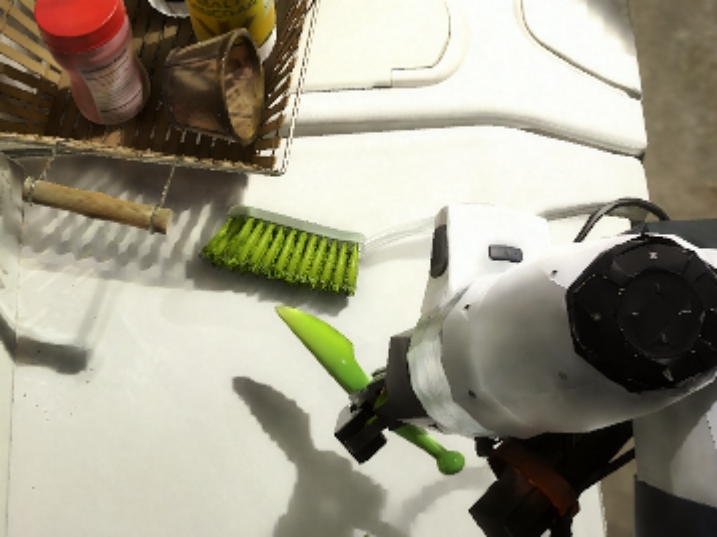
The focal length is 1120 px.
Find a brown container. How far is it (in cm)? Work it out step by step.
Position in the image: (229, 101)
Opposite edges: (213, 38), (213, 135)
Apparent span = 135 - 38 = 97 px
Real span ≈ 7.5 cm
Depth = focal length · real span / apparent span = 1120 · 7.5 / 97 = 86.6 cm
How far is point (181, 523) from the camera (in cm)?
85.1
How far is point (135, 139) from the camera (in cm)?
94.9
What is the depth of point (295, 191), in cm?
94.9
